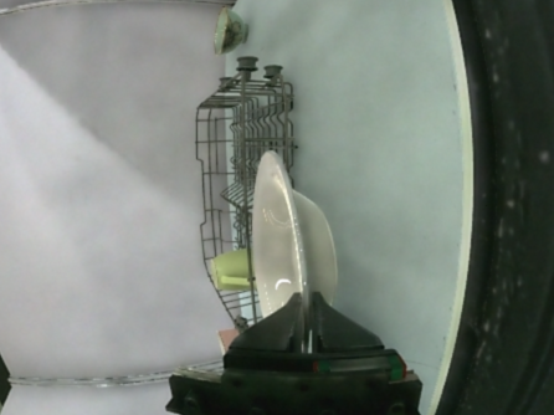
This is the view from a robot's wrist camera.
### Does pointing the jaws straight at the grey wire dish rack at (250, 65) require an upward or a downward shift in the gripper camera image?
Up.

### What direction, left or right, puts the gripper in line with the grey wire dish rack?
From what I can see, left.

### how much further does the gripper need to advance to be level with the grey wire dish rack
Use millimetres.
About 143 mm.

